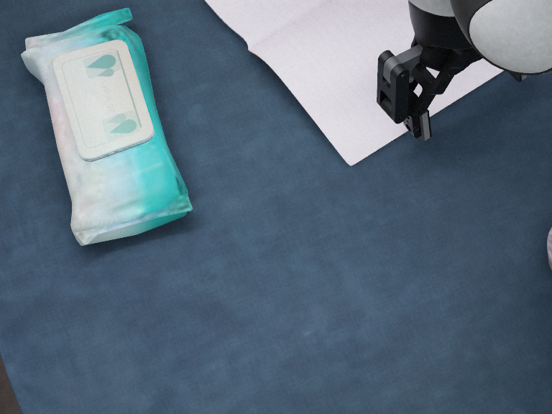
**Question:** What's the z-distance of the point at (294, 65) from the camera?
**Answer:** approximately 5.8 feet

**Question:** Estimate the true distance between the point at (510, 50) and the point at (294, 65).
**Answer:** approximately 1.2 feet

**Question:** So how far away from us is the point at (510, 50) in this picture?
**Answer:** approximately 4.7 feet

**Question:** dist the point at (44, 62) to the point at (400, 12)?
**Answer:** approximately 1.0 feet

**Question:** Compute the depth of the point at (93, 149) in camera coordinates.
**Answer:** approximately 5.6 feet

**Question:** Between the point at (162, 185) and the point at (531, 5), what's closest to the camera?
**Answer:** the point at (531, 5)

